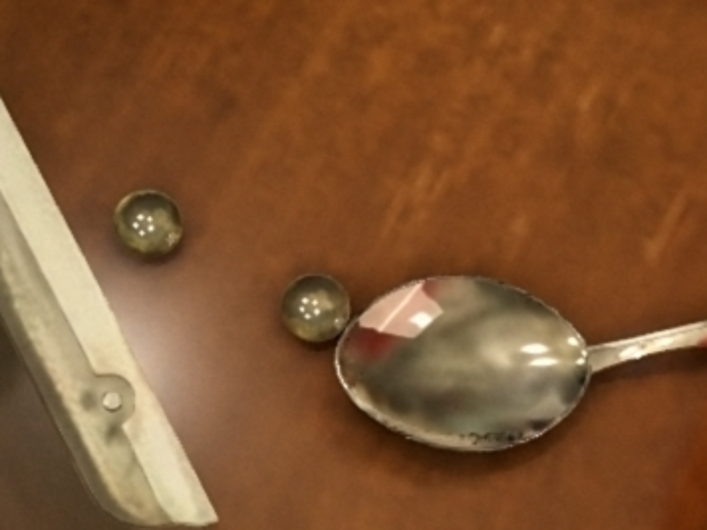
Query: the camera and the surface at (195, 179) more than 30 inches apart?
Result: yep
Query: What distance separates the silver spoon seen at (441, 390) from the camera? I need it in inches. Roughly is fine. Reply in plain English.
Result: Relative to the camera, the silver spoon seen at (441, 390) sits at a depth of 46 inches.
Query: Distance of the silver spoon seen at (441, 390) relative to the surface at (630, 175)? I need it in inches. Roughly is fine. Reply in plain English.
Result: The vector from the surface at (630, 175) to the silver spoon seen at (441, 390) has a length of 3 inches.
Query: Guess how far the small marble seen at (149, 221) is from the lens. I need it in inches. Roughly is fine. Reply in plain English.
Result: In this image, the depth of the small marble seen at (149, 221) is roughly 46 inches.
